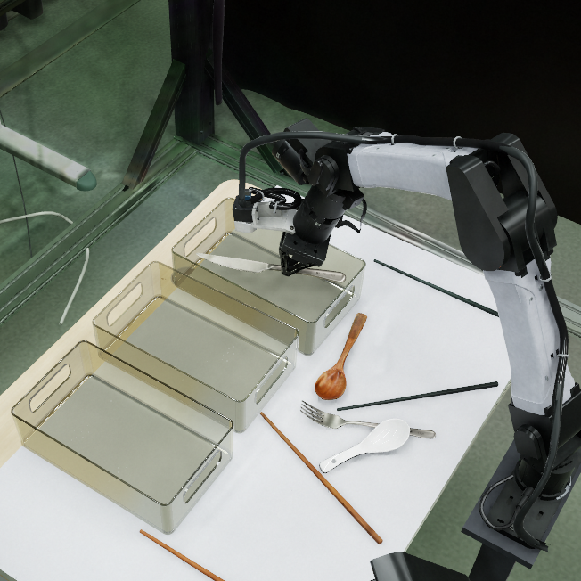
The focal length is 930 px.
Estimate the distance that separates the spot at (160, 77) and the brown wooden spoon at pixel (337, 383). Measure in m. 1.80 metres
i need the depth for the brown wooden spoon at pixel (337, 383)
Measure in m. 1.34 metres
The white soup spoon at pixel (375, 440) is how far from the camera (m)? 1.27 metres
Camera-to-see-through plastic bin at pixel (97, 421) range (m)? 1.27 metres
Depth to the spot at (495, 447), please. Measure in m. 2.04 metres
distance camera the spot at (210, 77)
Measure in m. 2.50 metres
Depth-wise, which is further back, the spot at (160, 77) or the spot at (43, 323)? The spot at (160, 77)
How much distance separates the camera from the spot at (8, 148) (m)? 2.60 metres
